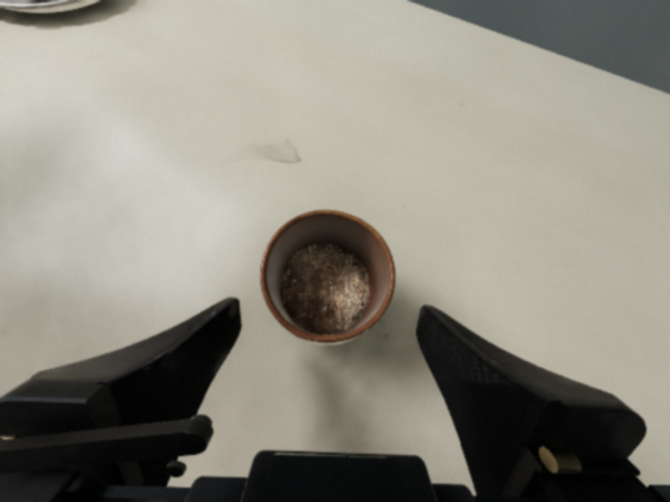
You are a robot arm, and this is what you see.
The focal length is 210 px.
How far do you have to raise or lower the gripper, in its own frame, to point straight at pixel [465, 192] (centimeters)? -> Up 5.9 centimeters.
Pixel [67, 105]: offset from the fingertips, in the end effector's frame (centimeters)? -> Left 27.2 centimeters, up 14.4 centimeters, forward 15.3 centimeters.
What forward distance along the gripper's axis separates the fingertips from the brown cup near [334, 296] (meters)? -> 0.024 meters.
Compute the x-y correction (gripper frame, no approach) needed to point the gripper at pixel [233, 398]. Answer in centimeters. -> Left 6.9 centimeters, down 7.2 centimeters.
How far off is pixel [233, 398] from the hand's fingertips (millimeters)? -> 100 millimeters.
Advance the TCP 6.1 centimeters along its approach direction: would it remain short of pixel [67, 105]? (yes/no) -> Yes.
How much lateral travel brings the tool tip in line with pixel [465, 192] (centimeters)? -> Right 13.7 centimeters.
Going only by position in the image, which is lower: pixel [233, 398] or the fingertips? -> Pixel [233, 398].
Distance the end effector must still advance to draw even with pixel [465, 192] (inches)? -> 4.9 inches.
